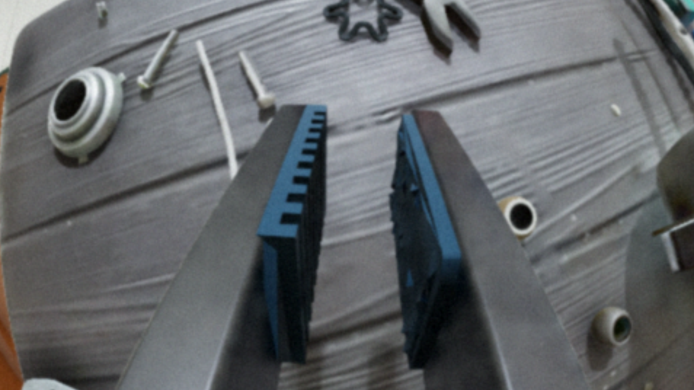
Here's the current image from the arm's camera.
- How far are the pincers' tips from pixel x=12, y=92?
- About 19.9cm
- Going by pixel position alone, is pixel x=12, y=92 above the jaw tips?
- Yes
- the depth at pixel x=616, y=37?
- About 14.3cm
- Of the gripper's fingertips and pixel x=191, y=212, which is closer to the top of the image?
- The gripper's fingertips
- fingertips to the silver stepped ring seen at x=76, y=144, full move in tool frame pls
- 11.4cm left, 1.4cm down and 4.0cm forward
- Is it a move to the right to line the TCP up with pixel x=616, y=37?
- Yes
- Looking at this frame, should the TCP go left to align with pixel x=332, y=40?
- Yes
